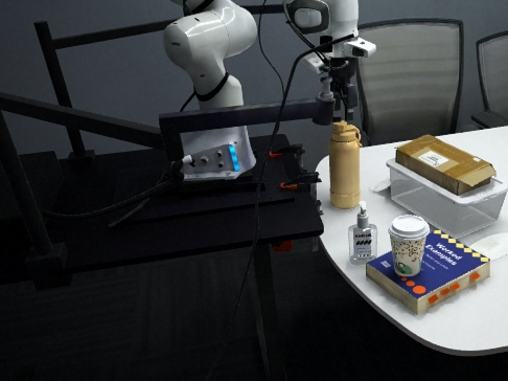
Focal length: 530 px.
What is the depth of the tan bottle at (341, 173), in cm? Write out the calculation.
Real span ≈ 8.8 cm
Opposite edges: (329, 173), (359, 173)
Span in pixels = 359 − 329 = 30 px
Distance = focal length × real span / span in pixels = 530 × 8.8 / 30 = 155.5 cm
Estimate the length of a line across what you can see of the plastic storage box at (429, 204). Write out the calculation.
Real span ≈ 32.1 cm
Opposite edges: (391, 197), (497, 218)
Span in pixels = √((497 − 391)² + (218 − 197)²) = 108 px
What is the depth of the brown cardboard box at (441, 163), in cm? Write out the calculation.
Real span ≈ 27.1 cm
Opposite edges: (403, 144), (484, 185)
Span in pixels = √((484 − 403)² + (185 − 144)²) = 91 px
Distance = focal length × real span / span in pixels = 530 × 27.1 / 91 = 157.8 cm
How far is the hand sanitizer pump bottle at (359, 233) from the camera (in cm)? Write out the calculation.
Real span ≈ 7.1 cm
Opposite edges: (348, 233), (377, 233)
Span in pixels = 377 − 348 = 29 px
Distance = focal length × real span / span in pixels = 530 × 7.1 / 29 = 129.8 cm
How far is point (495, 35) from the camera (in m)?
2.455
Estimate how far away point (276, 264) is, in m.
2.619
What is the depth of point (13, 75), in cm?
247.0
